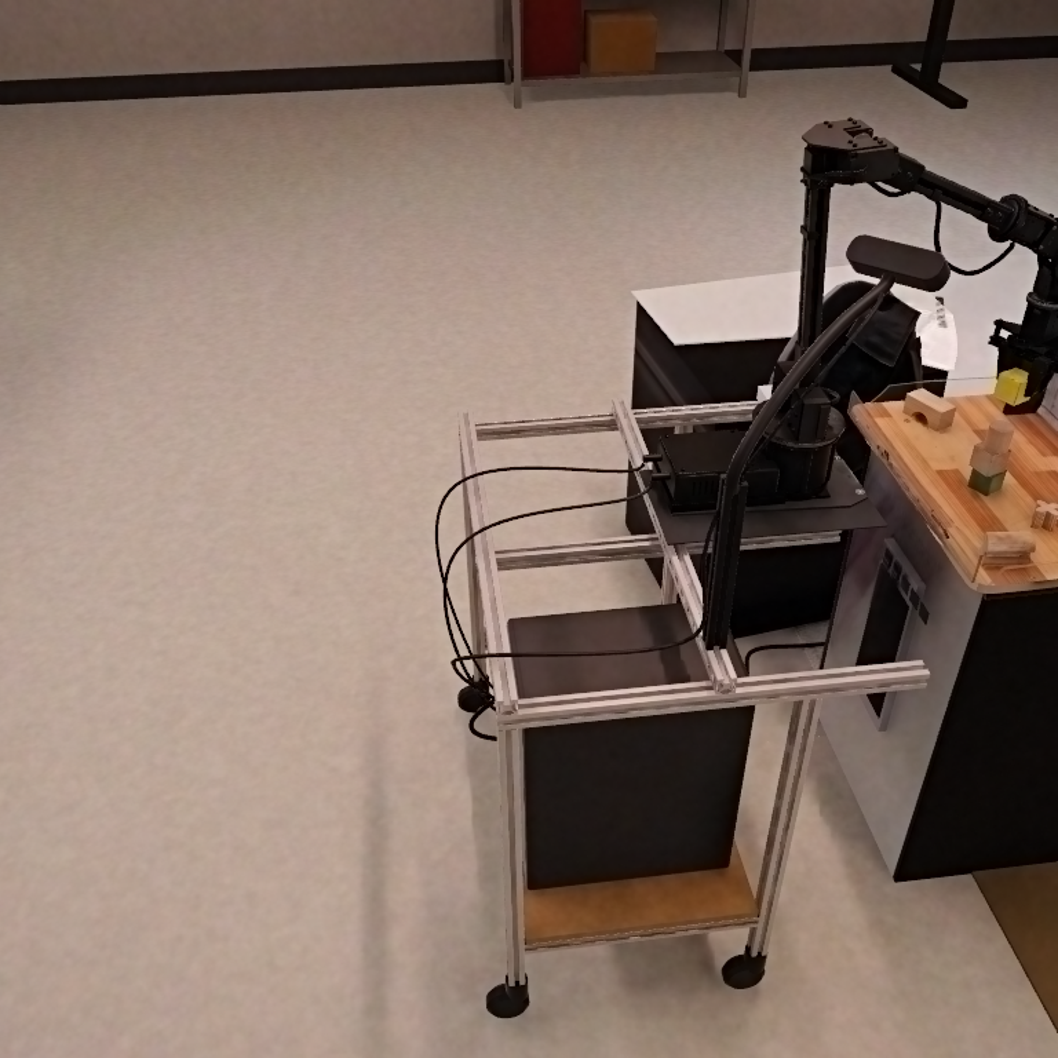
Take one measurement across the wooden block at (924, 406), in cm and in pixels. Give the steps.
Physical span ≈ 6.9 cm
Opposite edges: (906, 396), (952, 422)
Span in the image = √((952 − 906)² + (422 − 396)²) = 53 px
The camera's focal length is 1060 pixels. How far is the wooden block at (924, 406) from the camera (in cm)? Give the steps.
Distance from the camera = focal length × physical span / span in the image = 1060 × 6.9 / 53 = 138.0 cm
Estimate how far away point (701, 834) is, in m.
1.240
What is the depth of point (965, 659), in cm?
121.9
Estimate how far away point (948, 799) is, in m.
1.369
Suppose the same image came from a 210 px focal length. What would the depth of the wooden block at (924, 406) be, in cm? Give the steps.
Distance from the camera = focal length × physical span / span in the image = 210 × 6.9 / 53 = 27.3 cm
